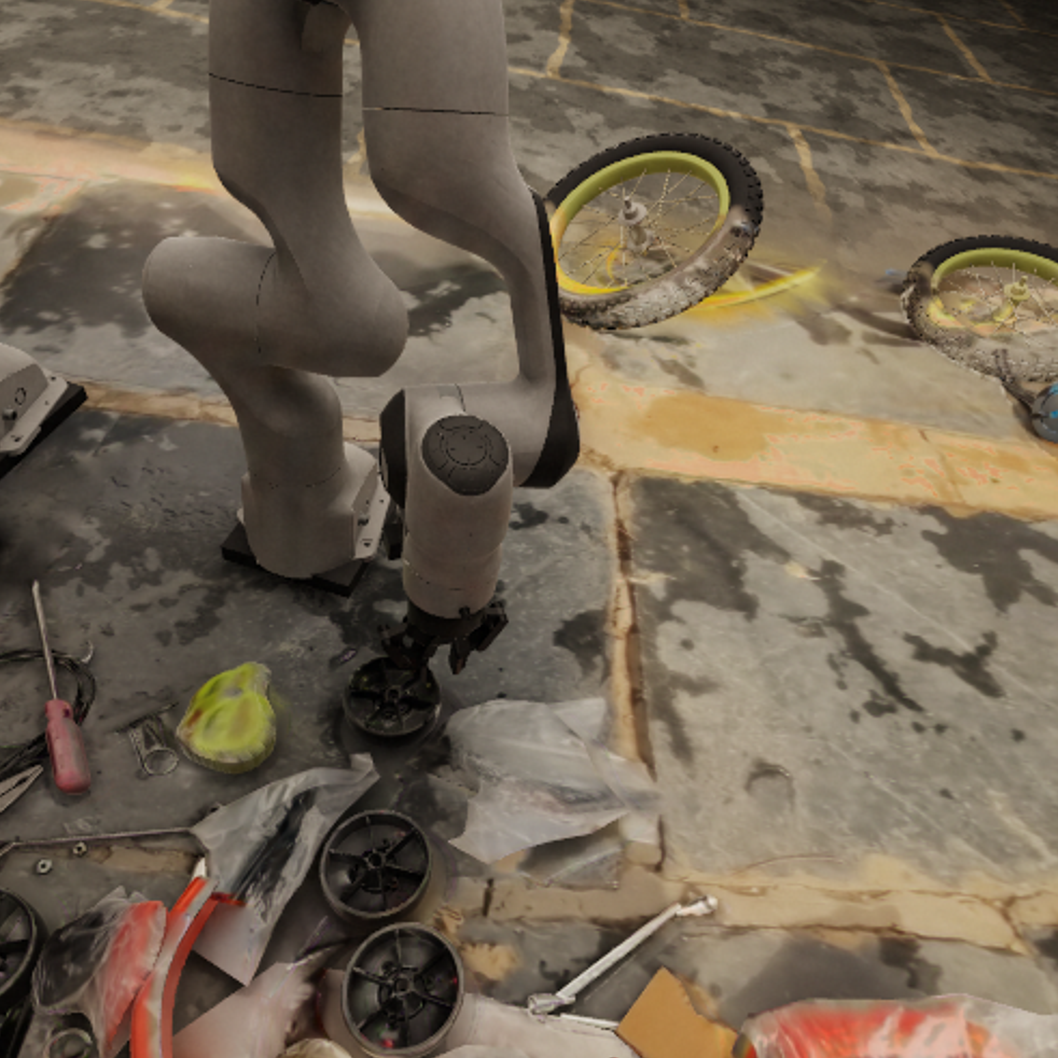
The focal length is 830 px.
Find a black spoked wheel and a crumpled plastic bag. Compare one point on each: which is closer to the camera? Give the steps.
Black spoked wheel: at (384, 688), depth ≈ 94.9 cm
Crumpled plastic bag: at (274, 824), depth ≈ 82.4 cm
Depths: 82.4 < 94.9
Answer: crumpled plastic bag
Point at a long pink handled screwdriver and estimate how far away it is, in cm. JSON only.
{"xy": [61, 727], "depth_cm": 84.7}
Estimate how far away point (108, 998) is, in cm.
66.7
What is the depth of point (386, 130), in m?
0.599
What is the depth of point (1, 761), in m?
0.840
